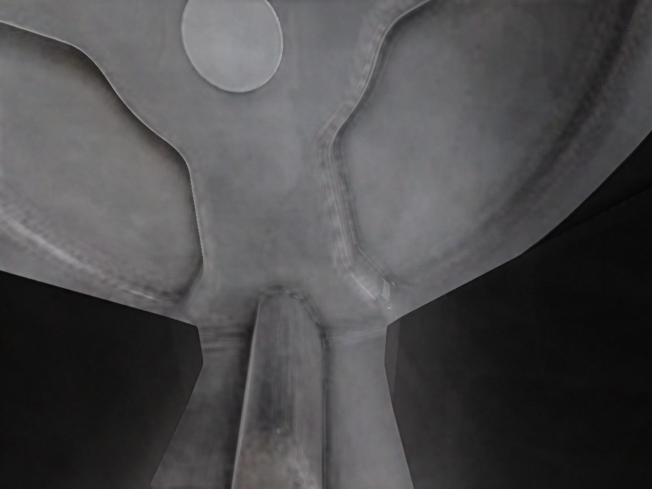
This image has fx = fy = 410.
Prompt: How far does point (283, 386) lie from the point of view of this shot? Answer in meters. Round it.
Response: 0.12 m, roughly.

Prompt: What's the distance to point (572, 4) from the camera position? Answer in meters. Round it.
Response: Close to 0.11 m.

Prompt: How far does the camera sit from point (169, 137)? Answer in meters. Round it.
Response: I'd say 0.11 m.

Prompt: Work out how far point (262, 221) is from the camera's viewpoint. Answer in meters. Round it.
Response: Roughly 0.13 m from the viewpoint.

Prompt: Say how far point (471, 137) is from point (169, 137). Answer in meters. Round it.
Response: Close to 0.09 m.

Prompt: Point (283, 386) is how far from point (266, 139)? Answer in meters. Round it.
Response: Estimated: 0.07 m.

